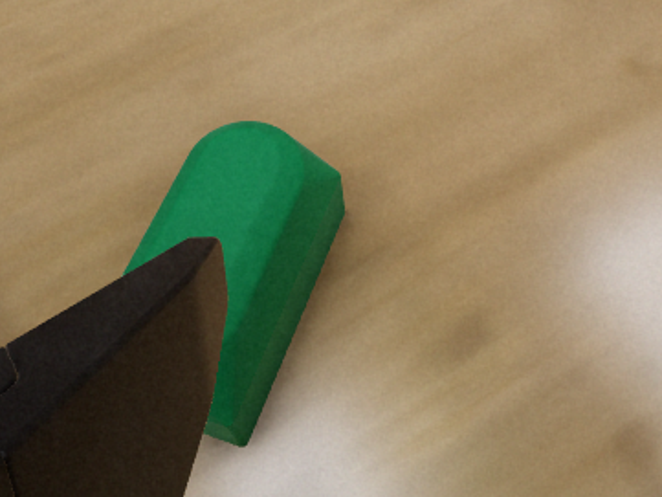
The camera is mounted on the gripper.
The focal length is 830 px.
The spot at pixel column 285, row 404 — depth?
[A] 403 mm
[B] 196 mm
B
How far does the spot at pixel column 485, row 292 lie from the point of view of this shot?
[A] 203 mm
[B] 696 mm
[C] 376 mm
A
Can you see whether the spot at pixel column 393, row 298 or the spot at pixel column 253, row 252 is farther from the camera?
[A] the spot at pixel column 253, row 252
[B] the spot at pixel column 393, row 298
B
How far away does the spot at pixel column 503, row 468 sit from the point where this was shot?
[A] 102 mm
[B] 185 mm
B
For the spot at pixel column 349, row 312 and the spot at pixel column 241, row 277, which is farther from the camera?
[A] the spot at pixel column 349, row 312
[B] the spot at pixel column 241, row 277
A
